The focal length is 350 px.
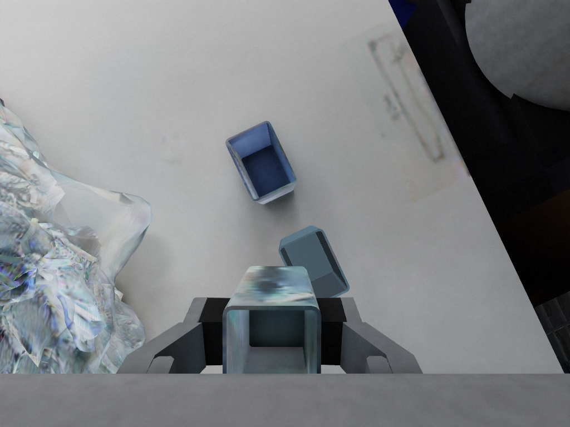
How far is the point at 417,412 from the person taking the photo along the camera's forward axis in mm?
71

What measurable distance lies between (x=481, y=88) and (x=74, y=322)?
0.320m

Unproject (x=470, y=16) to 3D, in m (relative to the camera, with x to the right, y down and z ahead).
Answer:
(0.138, -0.147, 0.261)

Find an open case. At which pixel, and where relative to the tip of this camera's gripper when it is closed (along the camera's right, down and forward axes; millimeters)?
(254, 147), offset (-19, -87, 125)

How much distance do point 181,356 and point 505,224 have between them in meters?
0.667

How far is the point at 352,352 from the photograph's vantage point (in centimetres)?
11.2

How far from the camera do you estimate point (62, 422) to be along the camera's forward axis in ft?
0.226

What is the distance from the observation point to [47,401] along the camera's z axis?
7.3 centimetres

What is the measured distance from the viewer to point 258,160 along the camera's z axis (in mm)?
277

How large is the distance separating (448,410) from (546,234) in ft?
2.175

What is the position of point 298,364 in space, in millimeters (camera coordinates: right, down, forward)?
(6, 67, 155)

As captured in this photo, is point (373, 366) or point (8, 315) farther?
point (8, 315)

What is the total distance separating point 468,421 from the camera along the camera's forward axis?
0.228 ft

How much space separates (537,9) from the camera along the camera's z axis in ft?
0.697

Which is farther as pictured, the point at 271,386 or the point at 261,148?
the point at 261,148

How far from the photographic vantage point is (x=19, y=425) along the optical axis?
0.068 meters

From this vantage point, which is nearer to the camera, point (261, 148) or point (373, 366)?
point (373, 366)
